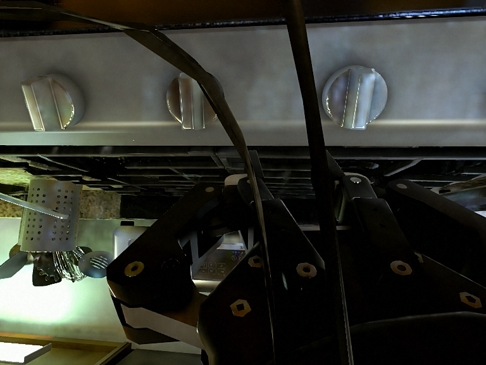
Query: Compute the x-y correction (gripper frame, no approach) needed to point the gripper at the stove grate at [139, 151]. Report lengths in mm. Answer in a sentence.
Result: The alignment correction needed for the stove grate at [139, 151] in the tool frame is 136 mm to the left and 50 mm down.
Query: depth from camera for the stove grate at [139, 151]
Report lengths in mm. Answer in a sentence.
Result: The image puts the stove grate at [139, 151] at a depth of 319 mm.
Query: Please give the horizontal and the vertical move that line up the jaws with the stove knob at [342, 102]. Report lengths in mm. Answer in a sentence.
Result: The alignment correction needed for the stove knob at [342, 102] in the gripper's own frame is 52 mm to the right and 23 mm up.
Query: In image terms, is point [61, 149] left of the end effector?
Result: yes
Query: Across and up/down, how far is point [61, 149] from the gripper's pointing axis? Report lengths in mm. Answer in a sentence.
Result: The sideways and vertical offset from the gripper's axis to point [61, 149] is 232 mm to the left and 52 mm down.
